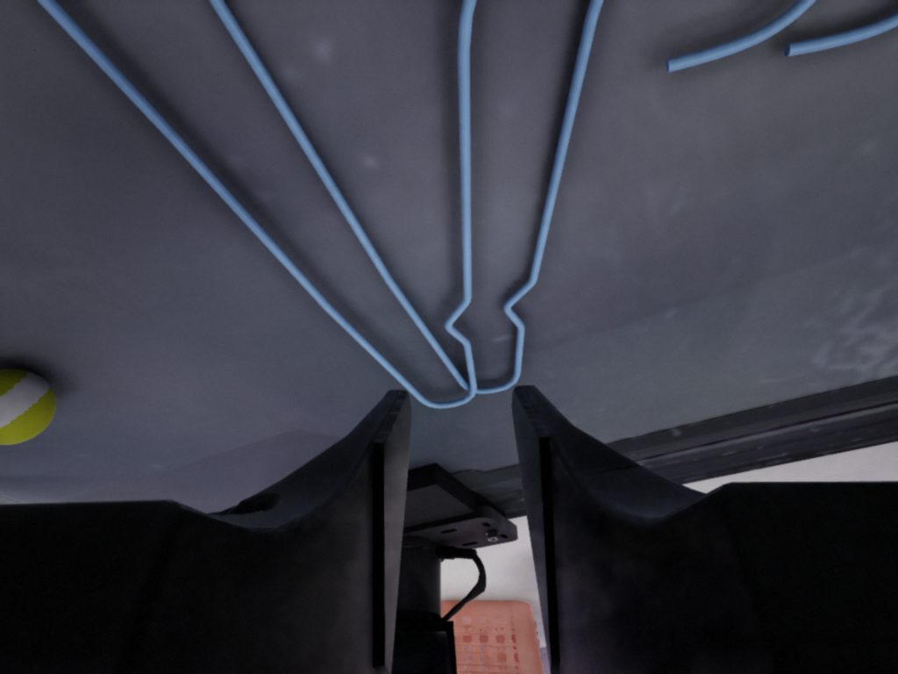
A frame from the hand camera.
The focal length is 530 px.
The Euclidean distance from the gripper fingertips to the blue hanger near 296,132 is eleven centimetres.
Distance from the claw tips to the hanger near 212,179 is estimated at thirteen centimetres.
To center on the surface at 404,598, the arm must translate left.
